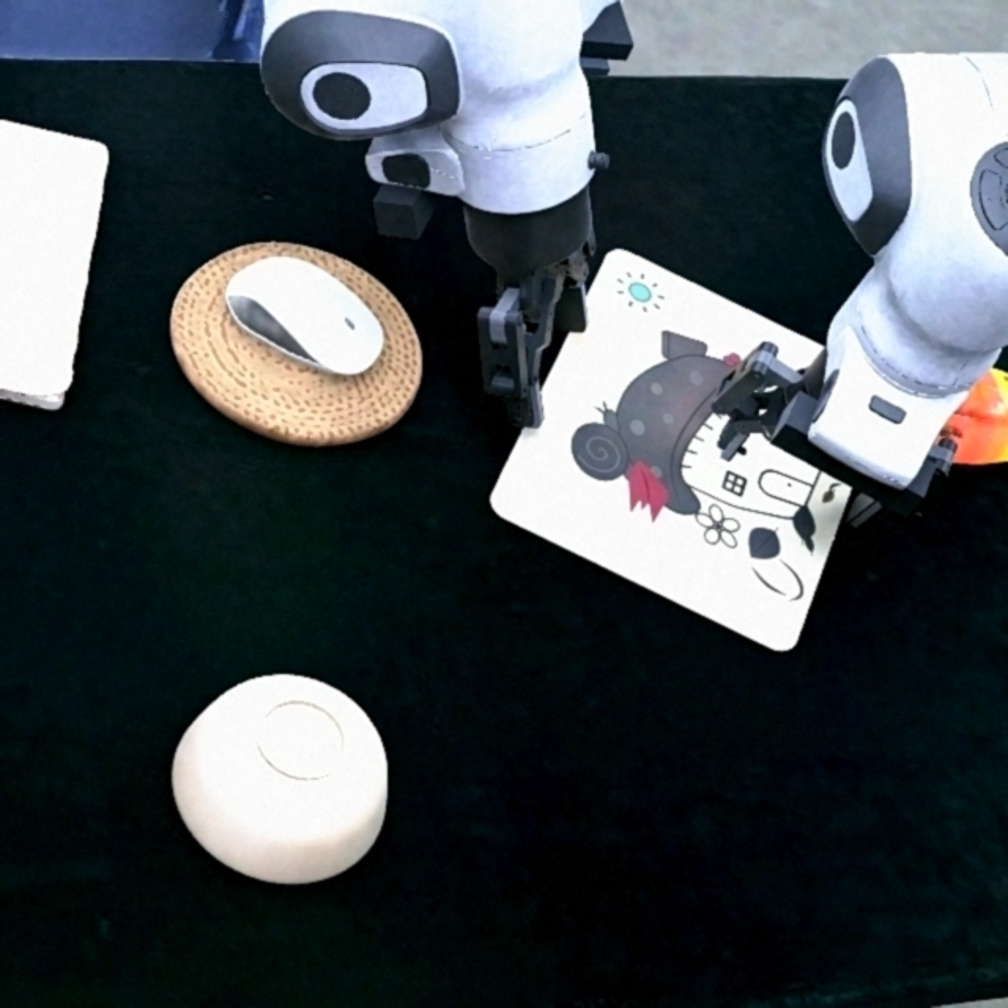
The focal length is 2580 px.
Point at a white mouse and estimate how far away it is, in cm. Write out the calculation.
Position in the image: (334, 318)
Edge pixels: (237, 272), (377, 356)
Apparent size = √((377 − 237)² + (356 − 272)²) = 163 px
True size ≈ 10.0 cm
Depth = focal length × true size ÷ apparent size = 2580 × 10.0 ÷ 163 = 158.3 cm
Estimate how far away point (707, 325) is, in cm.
170.9
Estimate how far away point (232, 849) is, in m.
1.35
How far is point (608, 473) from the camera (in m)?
1.60
